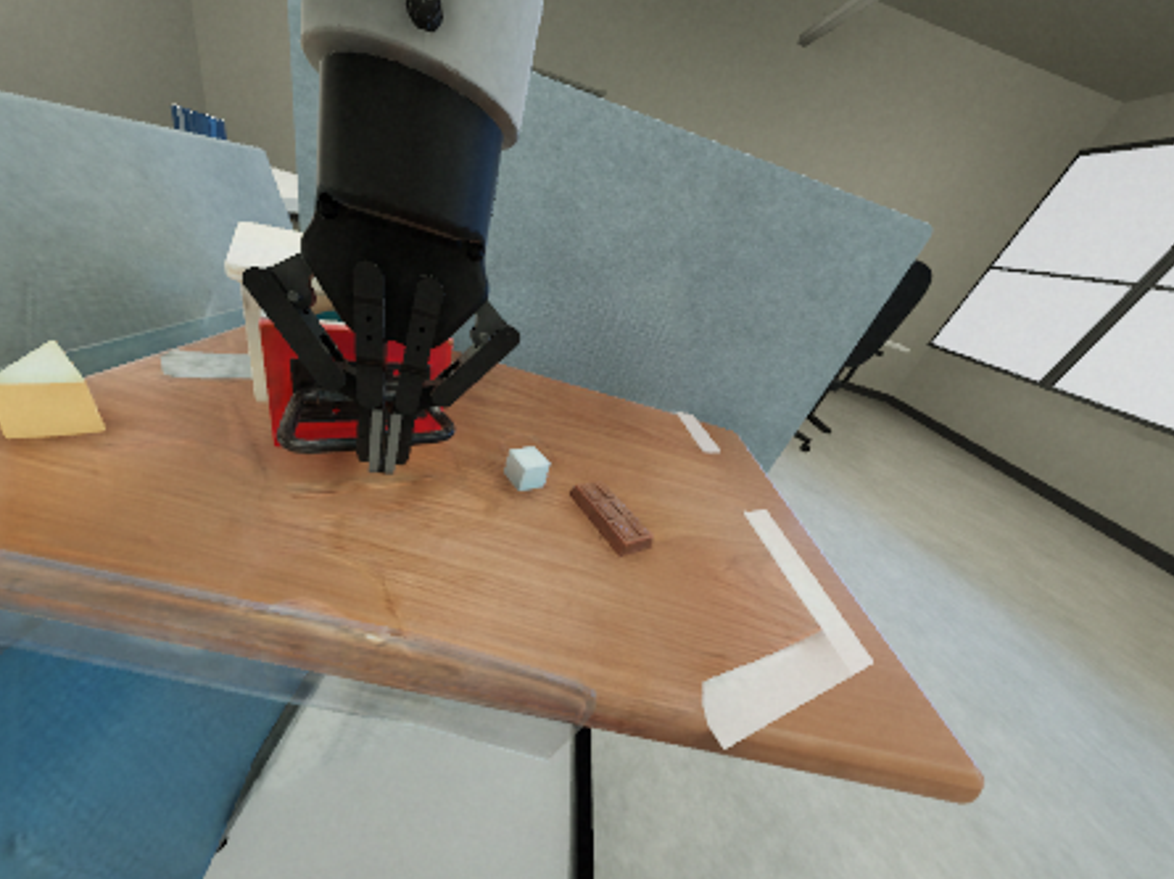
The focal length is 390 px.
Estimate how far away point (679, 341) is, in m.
0.494
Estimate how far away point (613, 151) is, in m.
0.401
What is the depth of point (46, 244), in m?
0.312
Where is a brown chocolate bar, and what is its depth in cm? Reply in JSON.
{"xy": [610, 526], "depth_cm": 27.6}
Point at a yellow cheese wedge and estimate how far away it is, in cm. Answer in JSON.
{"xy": [56, 389], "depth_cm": 21.2}
